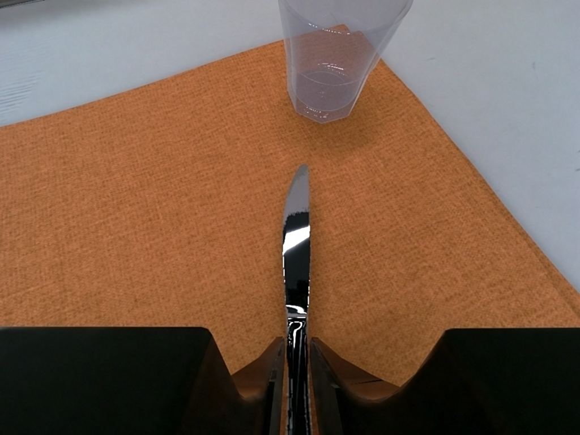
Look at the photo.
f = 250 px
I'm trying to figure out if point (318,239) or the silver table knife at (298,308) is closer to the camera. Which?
the silver table knife at (298,308)
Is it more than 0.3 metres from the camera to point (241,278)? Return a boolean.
false
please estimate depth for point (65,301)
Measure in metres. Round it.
0.17 metres
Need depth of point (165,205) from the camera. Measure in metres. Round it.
0.20 metres
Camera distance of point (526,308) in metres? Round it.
0.16 metres
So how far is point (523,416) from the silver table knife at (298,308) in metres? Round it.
0.12 metres
